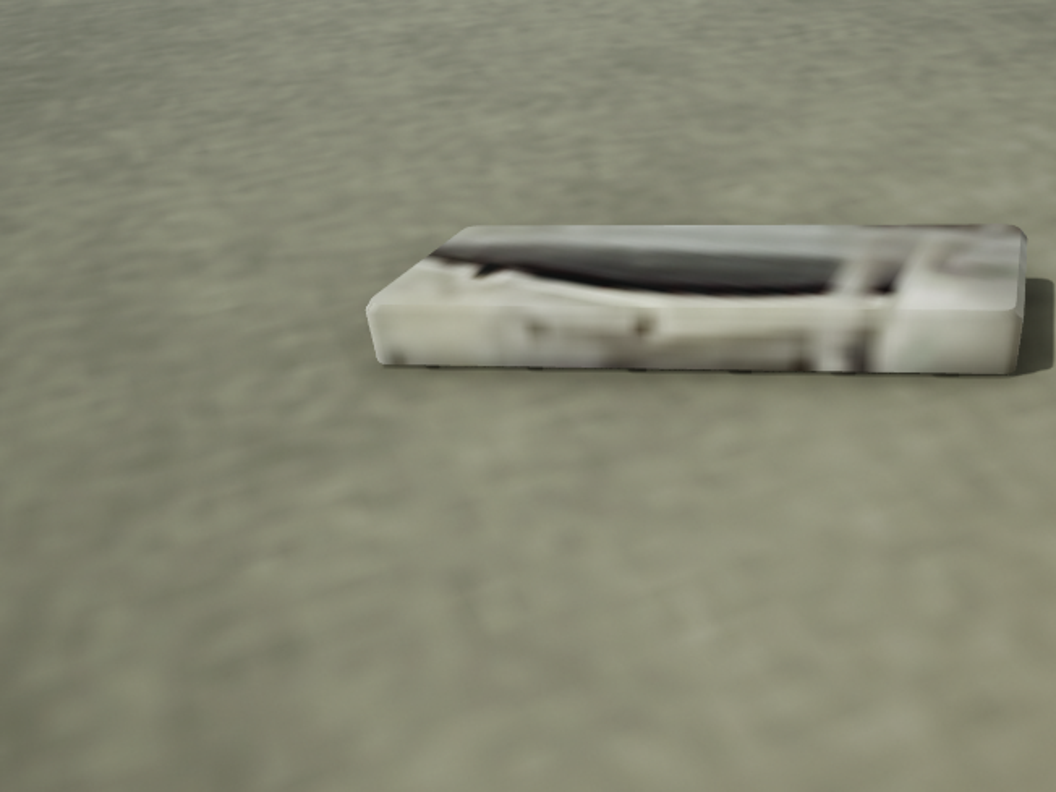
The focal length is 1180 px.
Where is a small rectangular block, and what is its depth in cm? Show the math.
Location: (719, 272)
Edges: (371, 298), (1025, 298)
Size in the image = 1025 − 371 = 654 px
Actual size ≈ 9.2 cm
Distance = focal length × actual size ÷ size in the image = 1180 × 9.2 ÷ 654 = 16.6 cm
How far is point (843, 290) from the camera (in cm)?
16.5
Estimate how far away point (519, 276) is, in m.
0.174
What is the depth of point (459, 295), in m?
0.170
